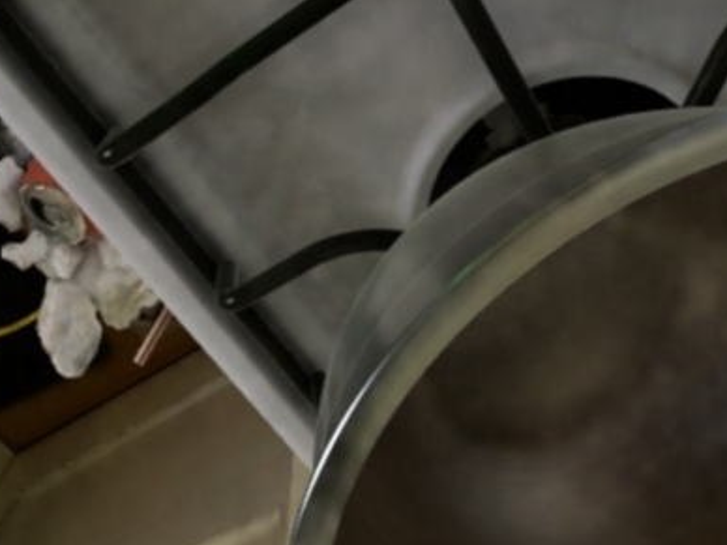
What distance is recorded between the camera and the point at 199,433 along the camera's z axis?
1097mm

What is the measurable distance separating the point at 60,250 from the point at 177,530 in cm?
56.4

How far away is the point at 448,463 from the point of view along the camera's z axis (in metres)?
0.22

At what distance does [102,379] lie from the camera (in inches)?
53.76

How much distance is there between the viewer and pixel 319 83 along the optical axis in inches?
8.97

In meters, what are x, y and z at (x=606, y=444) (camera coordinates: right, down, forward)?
(0.077, 0.055, 0.234)

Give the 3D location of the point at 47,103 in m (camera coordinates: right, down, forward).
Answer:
(-0.099, -0.053, 0.202)

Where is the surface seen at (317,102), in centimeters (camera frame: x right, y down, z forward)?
(-1.7, -5.9, 23.1)

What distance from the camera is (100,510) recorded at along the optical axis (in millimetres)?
1081

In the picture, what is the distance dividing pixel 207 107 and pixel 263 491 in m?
0.73

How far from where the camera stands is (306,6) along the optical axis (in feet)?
0.57

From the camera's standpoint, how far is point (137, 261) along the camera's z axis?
22.9cm

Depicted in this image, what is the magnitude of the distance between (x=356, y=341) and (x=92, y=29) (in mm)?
149

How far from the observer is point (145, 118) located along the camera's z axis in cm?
17.9

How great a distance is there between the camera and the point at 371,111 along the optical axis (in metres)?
0.23
